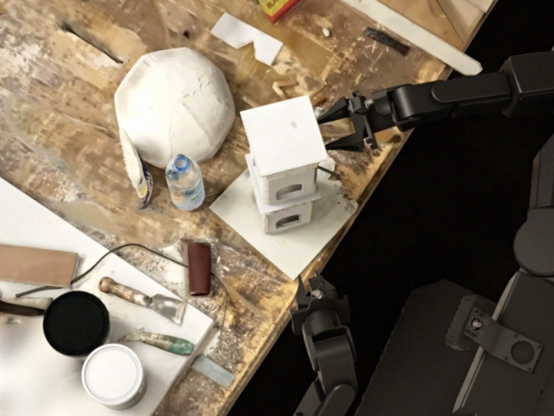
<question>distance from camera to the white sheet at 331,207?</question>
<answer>2.41 m</answer>
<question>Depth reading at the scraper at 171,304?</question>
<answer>2.31 m</answer>
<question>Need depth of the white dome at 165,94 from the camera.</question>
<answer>2.34 m</answer>
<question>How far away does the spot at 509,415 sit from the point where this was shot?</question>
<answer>1.91 m</answer>
